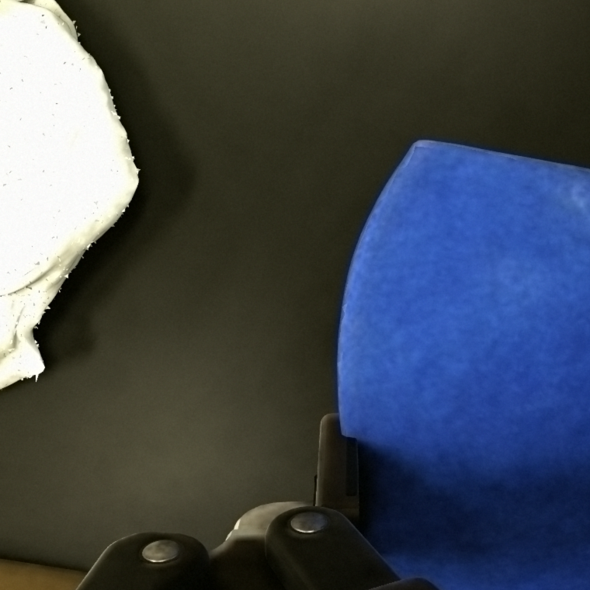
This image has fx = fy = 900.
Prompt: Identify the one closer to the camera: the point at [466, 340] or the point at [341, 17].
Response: The point at [466, 340]

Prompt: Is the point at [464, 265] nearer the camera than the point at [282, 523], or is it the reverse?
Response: The point at [282, 523]

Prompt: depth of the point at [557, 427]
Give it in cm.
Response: 14.3 cm

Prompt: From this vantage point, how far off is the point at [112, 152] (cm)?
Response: 24.6 cm

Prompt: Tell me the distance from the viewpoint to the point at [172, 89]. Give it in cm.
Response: 26.0 cm

